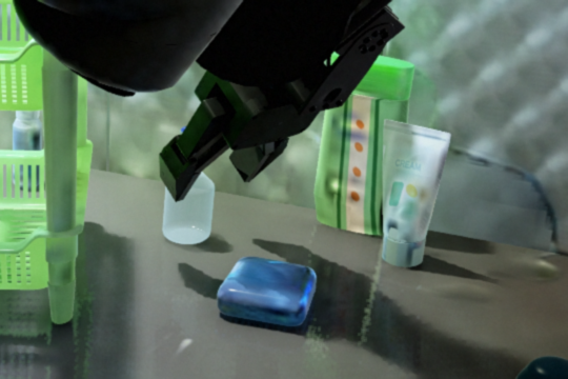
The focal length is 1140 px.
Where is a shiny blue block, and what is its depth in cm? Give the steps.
Location: (260, 286)
Opposite edges: (223, 282), (312, 298)
Size in the image = sqrt((312 - 223)^2 + (298 - 282)^2) = 90 px
Real size: about 6.7 cm
Depth = focal length * real size / size in the image = 1140 * 6.7 / 90 = 84.9 cm
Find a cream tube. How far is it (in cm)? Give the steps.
Location: (419, 166)
Opposite edges: (392, 240), (418, 126)
Size in the image = sqrt((418 - 392)^2 + (240 - 126)^2) = 117 px
Real size: about 9.5 cm
Depth = focal length * real size / size in the image = 1140 * 9.5 / 117 = 92.6 cm
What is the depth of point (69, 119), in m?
0.759
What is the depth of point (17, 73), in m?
0.753
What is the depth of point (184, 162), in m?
0.863
